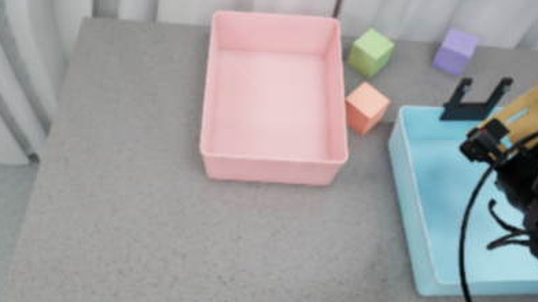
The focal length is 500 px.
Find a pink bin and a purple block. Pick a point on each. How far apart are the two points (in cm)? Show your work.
Pink bin: at (261, 66), depth: about 105.5 cm
Purple block: at (460, 43), depth: about 102.8 cm
Difference in the image plane: about 40.8 cm
Depth difference = 105.5 - 102.8 = 2.7 cm
Straight-line distance = sqrt(difference in the image plane^2 + depth difference^2) = sqrt(40.8^2 + 2.7^2) = 40.9 cm
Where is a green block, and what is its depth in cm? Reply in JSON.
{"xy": [373, 51], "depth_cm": 101.1}
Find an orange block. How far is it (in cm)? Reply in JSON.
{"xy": [369, 107], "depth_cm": 94.4}
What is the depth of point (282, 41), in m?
1.04
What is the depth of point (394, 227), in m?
0.90
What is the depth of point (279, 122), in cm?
98.8
